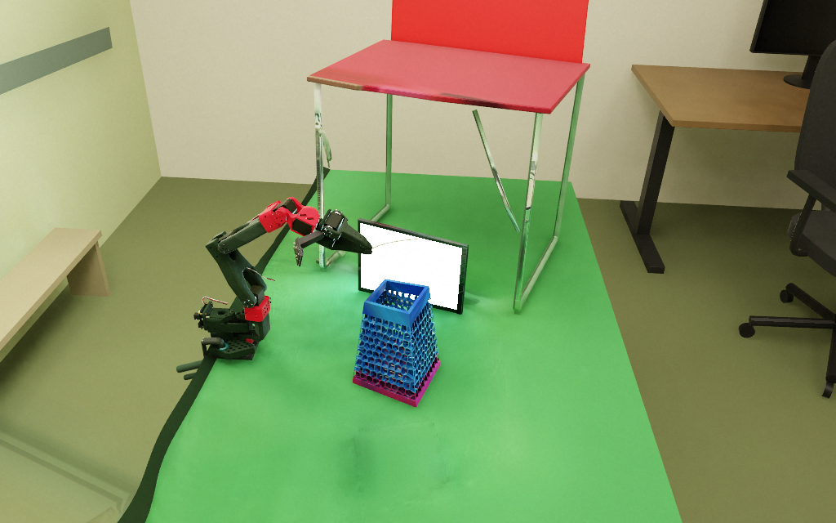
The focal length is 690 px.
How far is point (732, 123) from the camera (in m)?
2.651
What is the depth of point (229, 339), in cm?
135.8
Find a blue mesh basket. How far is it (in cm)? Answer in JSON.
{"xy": [419, 327], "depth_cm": 126.9}
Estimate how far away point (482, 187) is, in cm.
205.8
